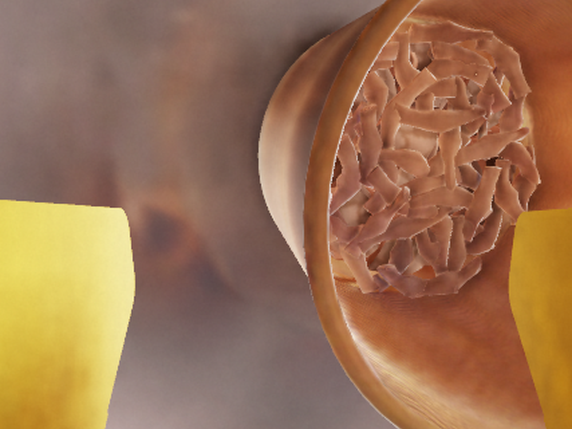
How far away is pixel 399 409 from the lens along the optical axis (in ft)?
0.89

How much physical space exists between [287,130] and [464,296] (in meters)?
0.20

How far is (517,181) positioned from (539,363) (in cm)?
39.4

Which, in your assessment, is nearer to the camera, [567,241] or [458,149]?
[567,241]

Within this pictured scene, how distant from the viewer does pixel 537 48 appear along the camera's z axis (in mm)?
410

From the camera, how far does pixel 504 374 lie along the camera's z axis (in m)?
0.36

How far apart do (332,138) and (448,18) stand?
238 mm

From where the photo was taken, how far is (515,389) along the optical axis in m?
0.35

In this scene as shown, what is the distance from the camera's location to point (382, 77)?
419 millimetres

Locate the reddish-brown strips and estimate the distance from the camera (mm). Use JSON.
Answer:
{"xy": [470, 192], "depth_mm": 450}

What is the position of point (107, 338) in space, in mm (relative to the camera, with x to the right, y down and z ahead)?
(-24, 17, 85)

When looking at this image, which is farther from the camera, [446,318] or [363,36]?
[446,318]

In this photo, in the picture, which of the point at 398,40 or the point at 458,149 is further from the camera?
the point at 458,149

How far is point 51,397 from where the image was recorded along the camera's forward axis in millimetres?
64

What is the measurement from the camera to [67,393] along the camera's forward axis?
0.07m

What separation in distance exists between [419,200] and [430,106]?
2.48 inches

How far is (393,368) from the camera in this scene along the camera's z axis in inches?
13.16

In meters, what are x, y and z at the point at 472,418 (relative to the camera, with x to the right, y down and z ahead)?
(0.094, 0.103, 0.314)
